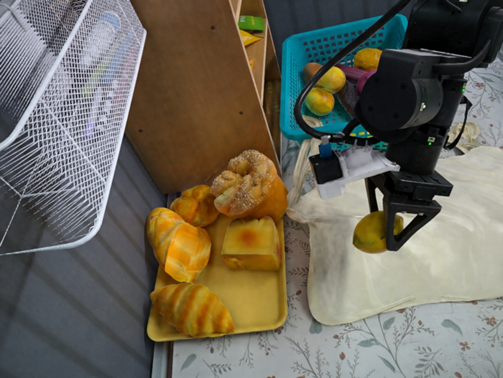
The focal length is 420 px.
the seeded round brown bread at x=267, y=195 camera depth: 68.6 cm
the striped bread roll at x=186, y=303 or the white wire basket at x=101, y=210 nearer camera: The white wire basket
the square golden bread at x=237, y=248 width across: 9.1 cm
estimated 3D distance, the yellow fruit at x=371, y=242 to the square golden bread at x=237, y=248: 23.3 cm
